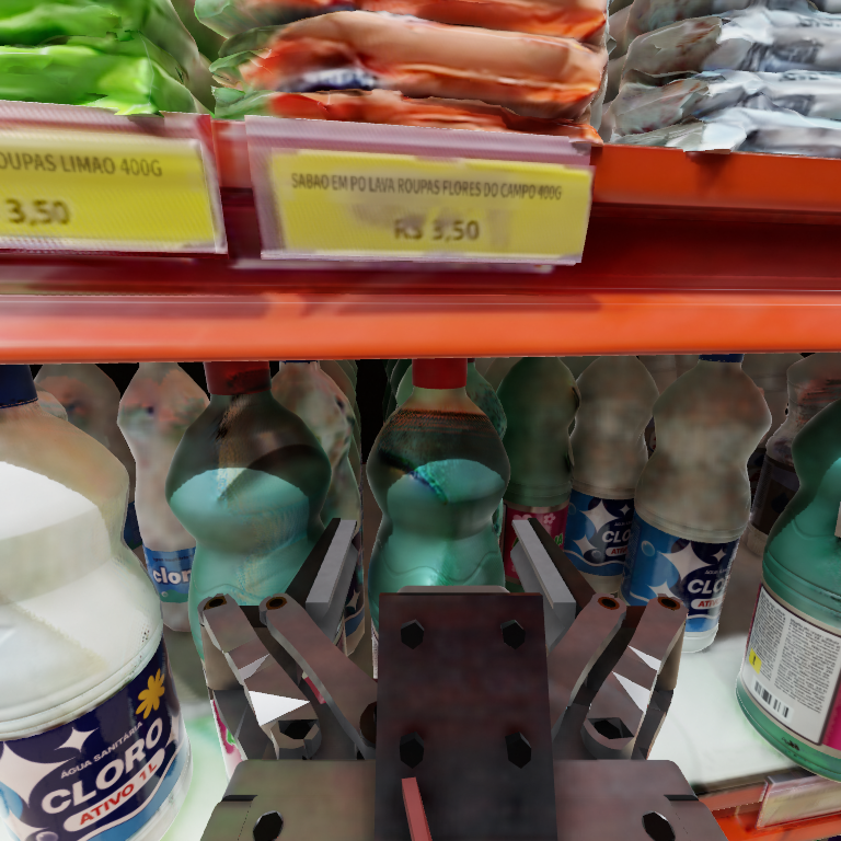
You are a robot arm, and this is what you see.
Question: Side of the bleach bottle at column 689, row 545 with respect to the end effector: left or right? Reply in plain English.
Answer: Relative to the gripper, the bleach bottle at column 689, row 545 is on the right.

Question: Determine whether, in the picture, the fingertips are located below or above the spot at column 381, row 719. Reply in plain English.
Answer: In the picture, the fingertips are above the spot at column 381, row 719.

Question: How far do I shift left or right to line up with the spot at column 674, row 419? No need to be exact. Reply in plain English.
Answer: With respect to the gripper tips, the lateral displacement of the spot at column 674, row 419 is 18 centimetres right.

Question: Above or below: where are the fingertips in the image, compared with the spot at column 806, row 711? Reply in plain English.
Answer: The fingertips appear above the spot at column 806, row 711 in the image.

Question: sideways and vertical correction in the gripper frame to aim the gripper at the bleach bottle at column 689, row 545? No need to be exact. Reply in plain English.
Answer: To line the gripper up with the bleach bottle at column 689, row 545 in its own frame, it should move 20 centimetres right and 6 centimetres down.

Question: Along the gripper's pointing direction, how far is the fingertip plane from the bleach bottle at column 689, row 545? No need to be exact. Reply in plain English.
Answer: Moving straight along its axis, the tool tip reaches the level of the bleach bottle at column 689, row 545 after 9 centimetres.

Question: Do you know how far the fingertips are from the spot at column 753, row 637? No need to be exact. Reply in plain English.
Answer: The spot at column 753, row 637 is located 25 centimetres from the end effector's fingertips.

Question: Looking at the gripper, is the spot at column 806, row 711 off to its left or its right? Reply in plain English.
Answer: With respect to the fingers, the spot at column 806, row 711 is located on the right.

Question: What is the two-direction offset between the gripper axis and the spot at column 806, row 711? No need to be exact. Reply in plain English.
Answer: The alignment correction needed for the spot at column 806, row 711 in the tool frame is 23 centimetres right and 12 centimetres down.

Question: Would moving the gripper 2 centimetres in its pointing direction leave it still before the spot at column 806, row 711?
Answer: no

